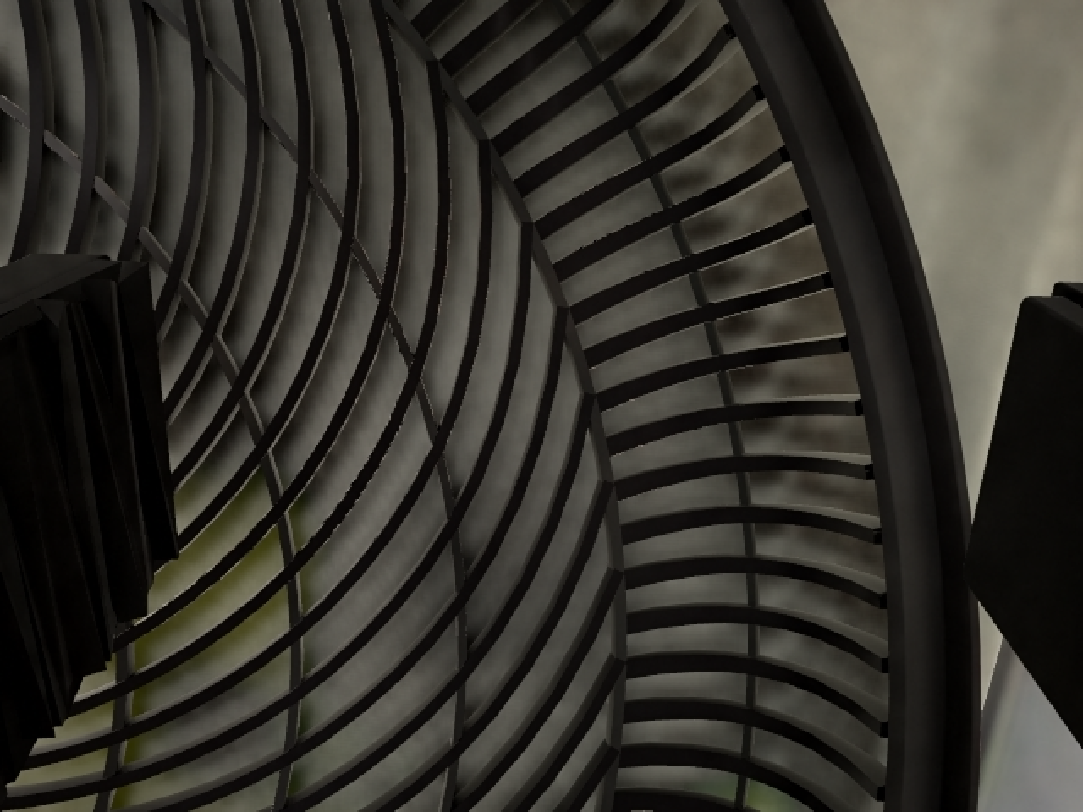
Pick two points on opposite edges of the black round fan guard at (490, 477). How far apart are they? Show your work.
Physical size ≈ 16.0 cm
Opposite edges: (490, 15), (490, 787)
Size in the image = 787 - 15 = 772 px
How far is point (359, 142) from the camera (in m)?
0.193
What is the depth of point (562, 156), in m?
0.198
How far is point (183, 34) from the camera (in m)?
0.188
